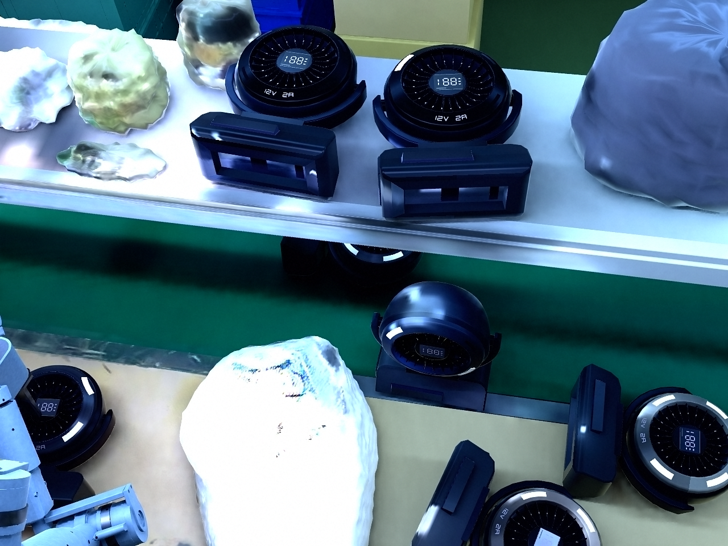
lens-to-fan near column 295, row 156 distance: 113 cm
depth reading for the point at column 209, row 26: 125 cm
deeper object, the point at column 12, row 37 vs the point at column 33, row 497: The point at column 12, row 37
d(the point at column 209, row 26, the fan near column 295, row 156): 28 cm
